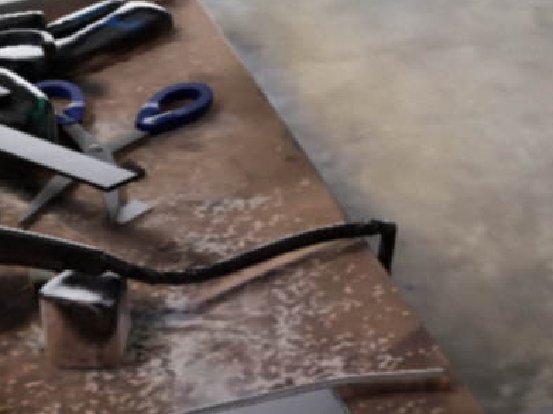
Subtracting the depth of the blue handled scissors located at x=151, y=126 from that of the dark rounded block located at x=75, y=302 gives -19.1 centimeters.
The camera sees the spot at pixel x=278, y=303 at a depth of 69.9 centimeters.
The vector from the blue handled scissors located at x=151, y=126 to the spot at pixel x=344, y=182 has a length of 161.6 centimeters.
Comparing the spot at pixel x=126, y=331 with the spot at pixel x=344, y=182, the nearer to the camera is the spot at pixel x=126, y=331.
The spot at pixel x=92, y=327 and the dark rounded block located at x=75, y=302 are 1.2 centimeters apart.
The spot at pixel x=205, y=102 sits 85.9 centimeters from the camera.
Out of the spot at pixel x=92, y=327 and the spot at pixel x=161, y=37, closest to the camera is the spot at pixel x=92, y=327.
